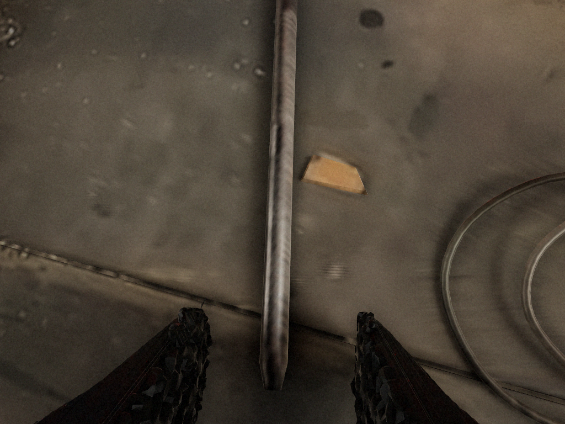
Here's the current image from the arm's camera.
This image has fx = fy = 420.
Q1. how much further does the gripper need to advance to be level with the metal rod
(Unit: centimeters)
A1. 2.4 cm forward.

Q2. how much further does the gripper need to advance to be level with pixel (286,52)
(Unit: centimeters)
A2. 5.9 cm forward.

Q3. how much further does the gripper need to advance to be level with the open metal ring at (497,200)
(Unit: centimeters)
A3. 2.7 cm forward.

